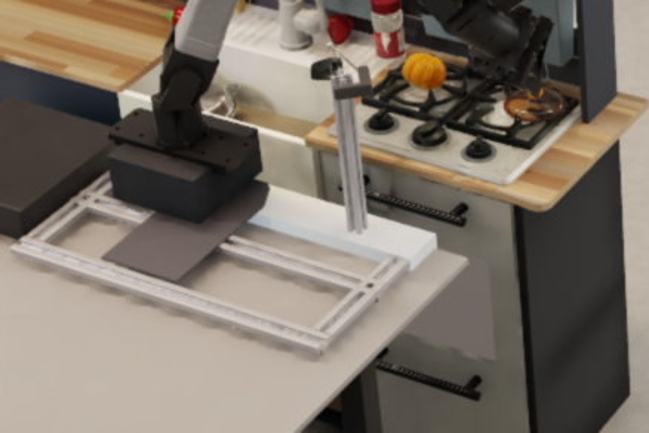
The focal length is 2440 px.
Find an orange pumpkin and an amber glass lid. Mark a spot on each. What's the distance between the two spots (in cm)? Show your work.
Orange pumpkin: pixel (421, 67), depth ≈ 338.1 cm
Amber glass lid: pixel (522, 100), depth ≈ 333.1 cm
Gap across the image ≈ 14.7 cm
Depth gap = 338.1 - 333.1 = 5.0 cm
Distance = sqrt(gap across the image^2 + depth gap^2) = sqrt(14.7^2 + 5.0^2) = 15.5 cm
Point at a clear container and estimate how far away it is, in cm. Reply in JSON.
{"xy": [388, 28], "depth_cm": 347.3}
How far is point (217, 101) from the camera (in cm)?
354.6
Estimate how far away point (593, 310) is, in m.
3.506
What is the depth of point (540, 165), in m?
3.275
